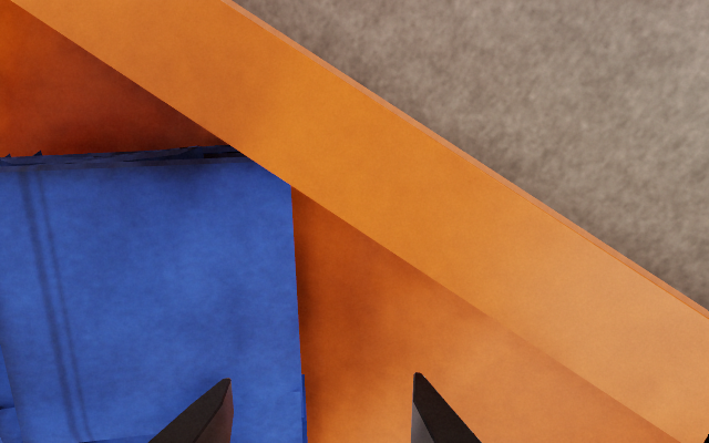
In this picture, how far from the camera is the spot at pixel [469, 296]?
91 millimetres or so.

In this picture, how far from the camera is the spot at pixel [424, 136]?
84 millimetres or so.

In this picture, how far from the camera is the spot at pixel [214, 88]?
90 millimetres or so.

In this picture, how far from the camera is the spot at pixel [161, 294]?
133 millimetres or so.

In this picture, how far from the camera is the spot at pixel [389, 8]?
138 millimetres or so.

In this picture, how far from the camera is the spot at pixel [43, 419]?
137 millimetres or so.

